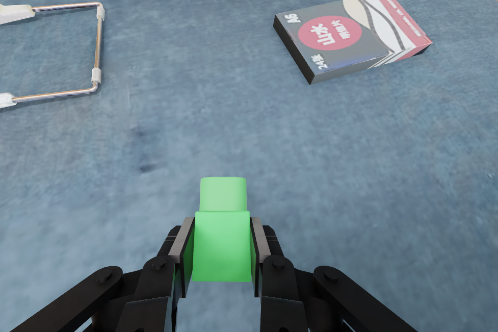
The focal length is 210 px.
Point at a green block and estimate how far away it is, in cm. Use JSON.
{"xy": [216, 254], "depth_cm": 11.1}
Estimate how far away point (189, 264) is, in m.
0.10
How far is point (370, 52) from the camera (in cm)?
22.8
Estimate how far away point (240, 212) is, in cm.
11.6
